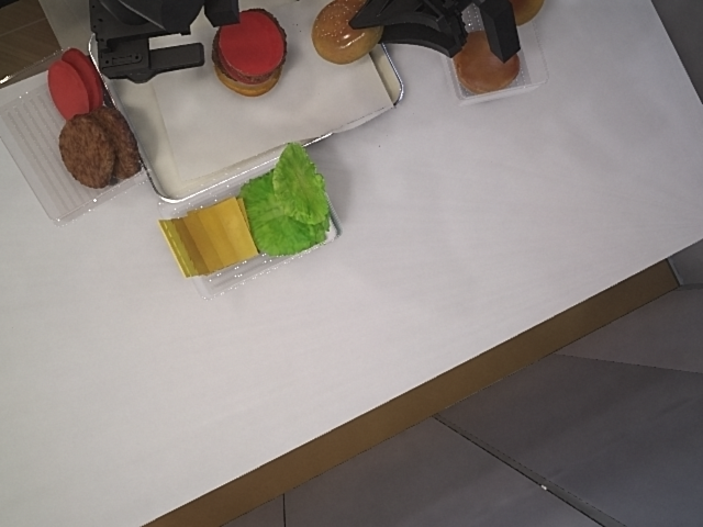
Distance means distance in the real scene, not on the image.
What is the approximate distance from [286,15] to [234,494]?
1.214 meters

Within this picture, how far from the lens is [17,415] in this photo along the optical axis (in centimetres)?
82.1

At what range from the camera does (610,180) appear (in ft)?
3.094

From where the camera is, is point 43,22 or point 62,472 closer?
point 62,472

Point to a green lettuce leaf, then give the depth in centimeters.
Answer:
[287, 183], 83.5 centimeters

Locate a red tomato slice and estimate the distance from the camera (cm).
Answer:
(76, 92), 81.5 cm

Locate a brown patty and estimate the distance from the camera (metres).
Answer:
(82, 158), 0.818 metres

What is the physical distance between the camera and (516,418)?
1363mm

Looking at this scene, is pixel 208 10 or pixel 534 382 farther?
pixel 534 382

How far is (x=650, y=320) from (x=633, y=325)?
0.045 metres

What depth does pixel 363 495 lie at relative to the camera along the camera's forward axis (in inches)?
52.89

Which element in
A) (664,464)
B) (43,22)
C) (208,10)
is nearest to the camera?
(208,10)

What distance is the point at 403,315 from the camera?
890 millimetres

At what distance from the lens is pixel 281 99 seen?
0.891m

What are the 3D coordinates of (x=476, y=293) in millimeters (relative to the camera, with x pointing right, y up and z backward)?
(176, -43, -905)

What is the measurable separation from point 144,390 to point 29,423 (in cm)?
14.8

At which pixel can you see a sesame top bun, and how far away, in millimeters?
(341, 44), 773 millimeters

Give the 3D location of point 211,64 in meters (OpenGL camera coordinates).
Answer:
(-0.194, 0.276, -0.884)

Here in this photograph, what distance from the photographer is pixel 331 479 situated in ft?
5.150

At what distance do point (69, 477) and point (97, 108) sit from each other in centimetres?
47.3

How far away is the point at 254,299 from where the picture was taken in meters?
0.868
